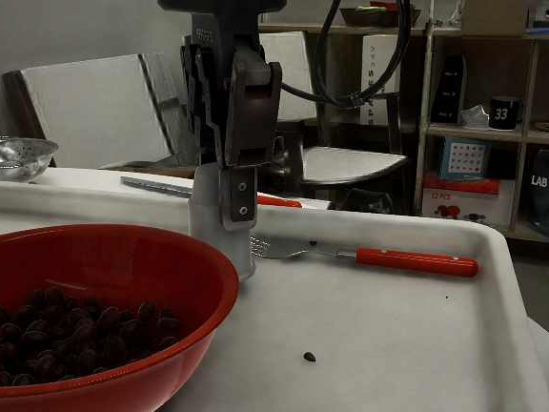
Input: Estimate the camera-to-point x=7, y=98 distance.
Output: Looks like 1.27 m.
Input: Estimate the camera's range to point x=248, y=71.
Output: Close to 0.31 m.
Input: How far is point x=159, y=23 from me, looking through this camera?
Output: I'd say 1.83 m.
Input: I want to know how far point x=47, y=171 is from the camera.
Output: It's about 0.69 m away.
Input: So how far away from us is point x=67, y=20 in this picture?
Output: Around 1.46 m.
